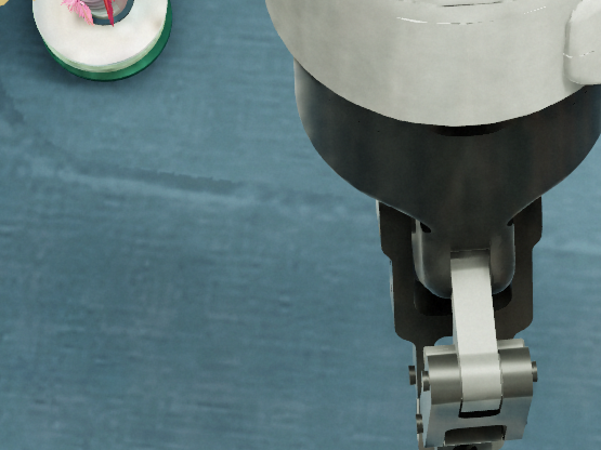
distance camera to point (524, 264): 43.3 in
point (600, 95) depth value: 41.4 in
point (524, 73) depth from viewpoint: 39.4 in
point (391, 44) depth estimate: 39.0 in
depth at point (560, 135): 41.1 in
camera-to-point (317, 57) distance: 39.9 in
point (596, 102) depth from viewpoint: 41.3 in
